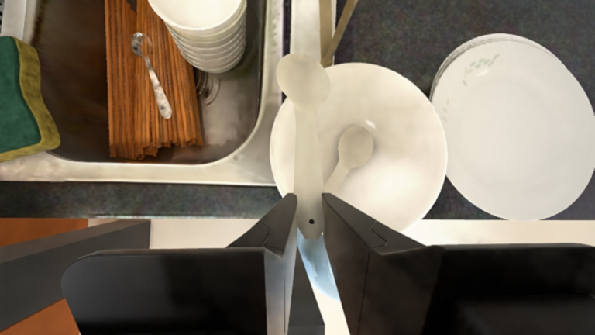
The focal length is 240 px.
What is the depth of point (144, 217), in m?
0.28
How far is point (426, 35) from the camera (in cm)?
32.8
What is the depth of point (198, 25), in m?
0.33
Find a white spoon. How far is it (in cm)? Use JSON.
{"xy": [305, 74], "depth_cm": 16.6}
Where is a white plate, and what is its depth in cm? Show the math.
Location: (528, 121)
Edges: (498, 41), (535, 220)
Size in pixels = √((535 − 498)² + (220 − 41)²) = 183 px
True size ≈ 19.9 cm
Distance = focal length × true size ÷ size in pixels = 240 × 19.9 ÷ 183 = 26.1 cm
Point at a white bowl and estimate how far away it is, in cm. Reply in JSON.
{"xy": [232, 43], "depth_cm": 34.0}
